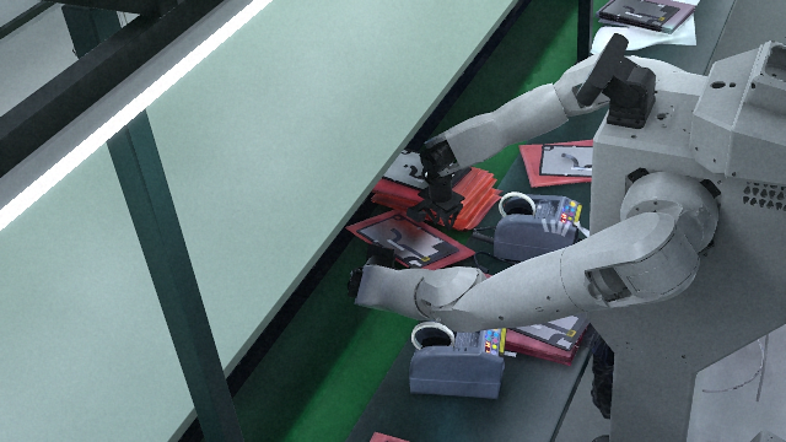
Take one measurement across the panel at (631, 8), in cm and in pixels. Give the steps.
Actual size: about 23.3 cm
Endpoints: (607, 3), (670, 17)
Apparent size = sqrt((670 - 607)^2 + (17 - 3)^2) = 65 px
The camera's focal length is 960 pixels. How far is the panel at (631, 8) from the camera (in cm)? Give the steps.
Distance from the camera = focal length * actual size / apparent size = 960 * 23.3 / 65 = 344.1 cm
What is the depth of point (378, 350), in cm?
221.8
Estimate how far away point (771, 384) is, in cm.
294.3
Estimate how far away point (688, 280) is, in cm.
148.7
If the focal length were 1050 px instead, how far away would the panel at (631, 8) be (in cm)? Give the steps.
Distance from the camera = focal length * actual size / apparent size = 1050 * 23.3 / 65 = 376.4 cm
